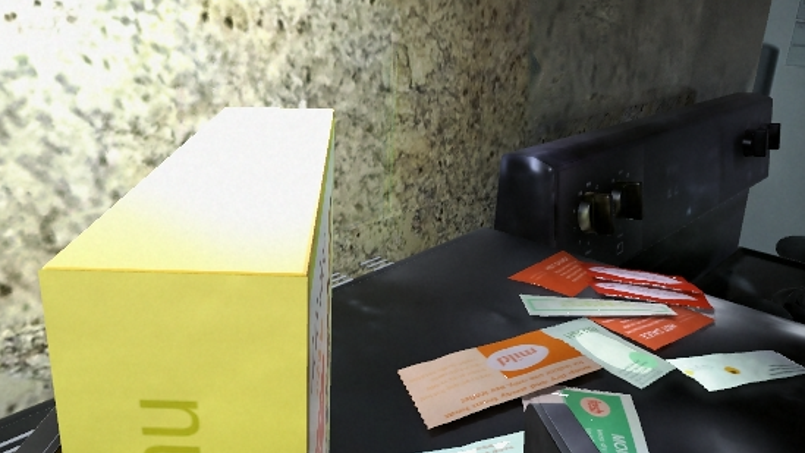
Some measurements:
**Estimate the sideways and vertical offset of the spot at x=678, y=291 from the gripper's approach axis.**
right by 24.8 cm, then down by 7.6 cm

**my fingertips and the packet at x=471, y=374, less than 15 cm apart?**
no

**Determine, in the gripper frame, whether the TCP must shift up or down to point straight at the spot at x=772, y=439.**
down

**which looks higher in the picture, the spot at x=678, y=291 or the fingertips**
the spot at x=678, y=291

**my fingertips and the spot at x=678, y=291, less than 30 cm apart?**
no

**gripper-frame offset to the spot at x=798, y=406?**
right by 24.3 cm, then down by 9.4 cm, then forward by 17.4 cm

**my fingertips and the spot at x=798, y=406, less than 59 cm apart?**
yes

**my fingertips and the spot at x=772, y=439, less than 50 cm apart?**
yes

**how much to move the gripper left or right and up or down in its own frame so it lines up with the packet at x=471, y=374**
right by 7.7 cm, then down by 8.4 cm

